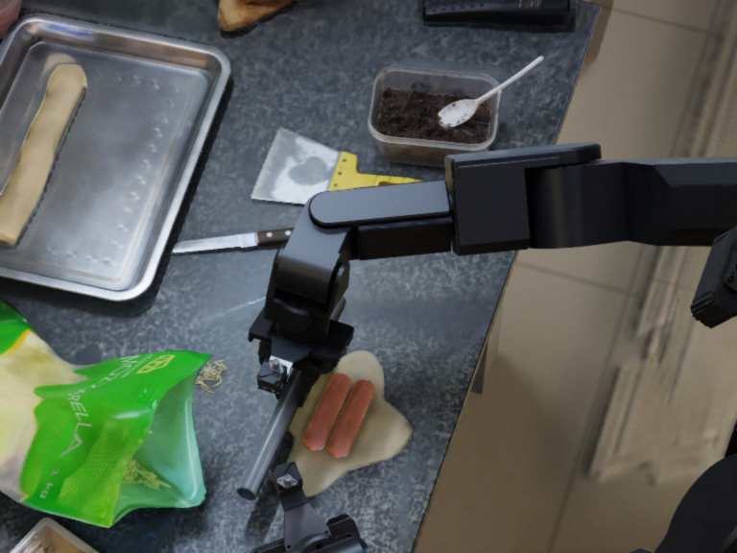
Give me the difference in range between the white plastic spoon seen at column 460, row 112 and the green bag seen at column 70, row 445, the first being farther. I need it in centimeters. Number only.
37

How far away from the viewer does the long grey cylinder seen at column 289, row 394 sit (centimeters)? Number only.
231

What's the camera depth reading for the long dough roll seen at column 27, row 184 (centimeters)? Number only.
251

